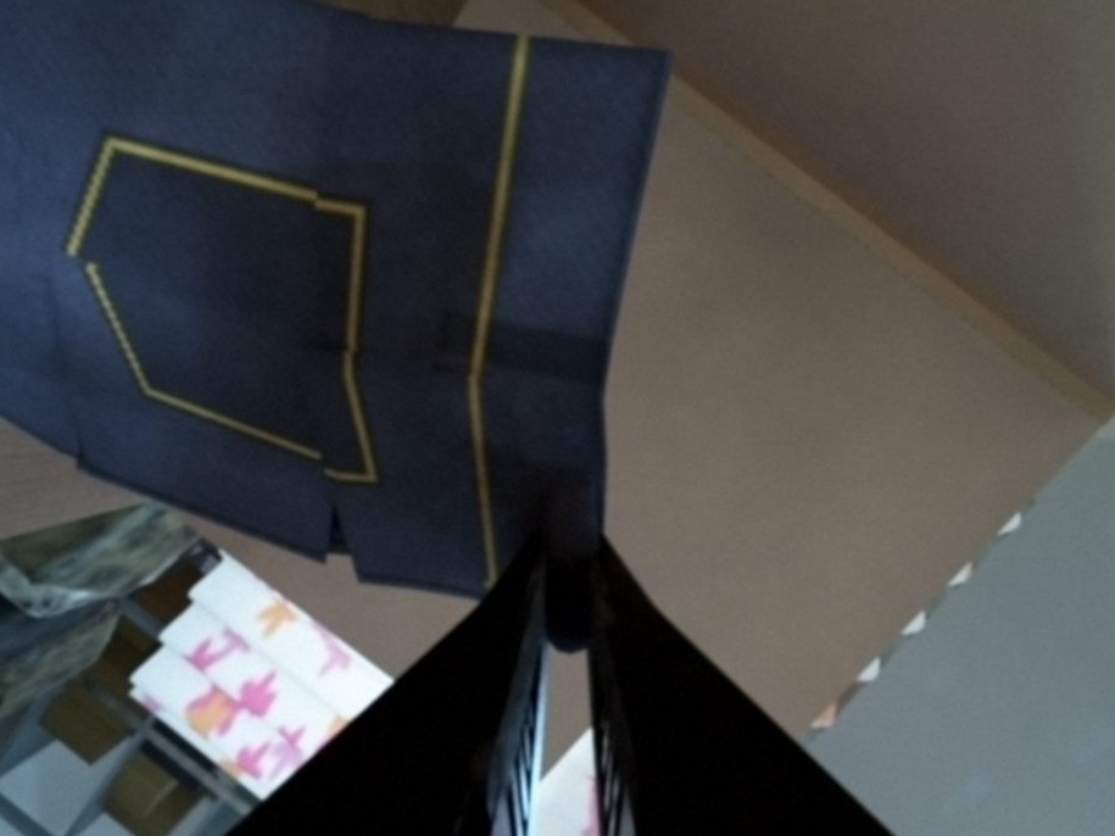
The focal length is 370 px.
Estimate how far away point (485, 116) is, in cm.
7.8
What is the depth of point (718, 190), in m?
0.394
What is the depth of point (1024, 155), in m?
0.258
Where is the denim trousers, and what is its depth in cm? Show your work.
Location: (267, 325)
Edges: (199, 517), (324, 3)
Size in the image = √((324 - 199)² + (517 - 3)²) = 529 px
Actual size ≈ 14.5 cm
Distance = focal length × actual size / size in the image = 370 × 14.5 / 529 = 10.1 cm
